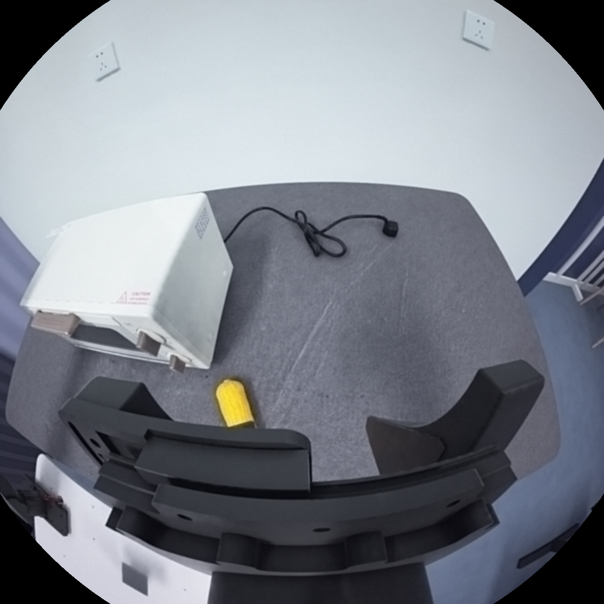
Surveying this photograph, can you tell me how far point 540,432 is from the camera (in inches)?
10.67

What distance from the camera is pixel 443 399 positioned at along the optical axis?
0.34 metres

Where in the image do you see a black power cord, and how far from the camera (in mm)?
(392, 226), 508 mm

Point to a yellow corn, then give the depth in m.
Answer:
[230, 408], 0.312 m

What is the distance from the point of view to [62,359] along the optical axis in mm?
384

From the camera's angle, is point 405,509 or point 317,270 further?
point 317,270

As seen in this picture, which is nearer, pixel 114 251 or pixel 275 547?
pixel 275 547

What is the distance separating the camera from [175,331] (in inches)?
10.15

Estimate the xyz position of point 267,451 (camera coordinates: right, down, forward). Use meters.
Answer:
(-0.006, 0.024, 0.034)

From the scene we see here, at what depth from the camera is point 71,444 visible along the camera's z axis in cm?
28.5

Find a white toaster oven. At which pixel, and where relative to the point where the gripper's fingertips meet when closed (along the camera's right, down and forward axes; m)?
[104,272], offset (-0.258, -0.117, 0.097)

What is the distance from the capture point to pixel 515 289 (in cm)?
44.3

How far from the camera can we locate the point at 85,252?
0.27 m

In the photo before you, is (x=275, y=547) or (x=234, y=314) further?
(x=234, y=314)

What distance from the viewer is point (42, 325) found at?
211 mm

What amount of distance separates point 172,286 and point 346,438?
311mm

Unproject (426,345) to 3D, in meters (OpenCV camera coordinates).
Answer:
(0.219, 0.077, 0.390)

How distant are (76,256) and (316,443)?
468 mm

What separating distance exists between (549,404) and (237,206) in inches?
34.91

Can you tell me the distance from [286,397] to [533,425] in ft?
1.60
